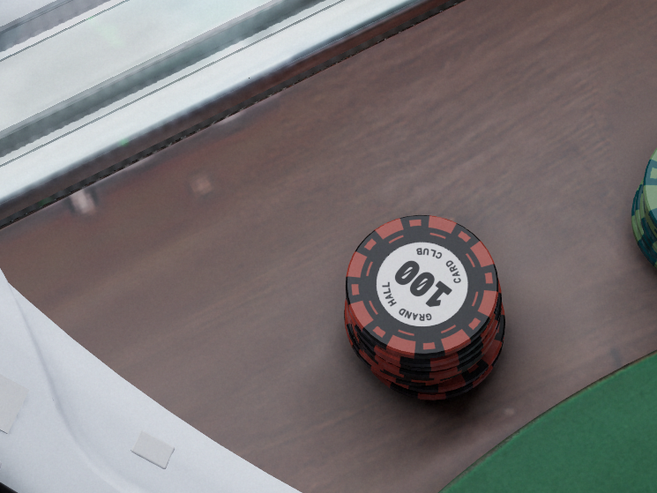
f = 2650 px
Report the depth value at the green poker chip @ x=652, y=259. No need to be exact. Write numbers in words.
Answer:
seventy-two centimetres
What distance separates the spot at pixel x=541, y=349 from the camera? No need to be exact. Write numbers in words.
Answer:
seventy-two centimetres
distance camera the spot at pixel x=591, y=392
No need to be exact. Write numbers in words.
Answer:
seventy-one centimetres
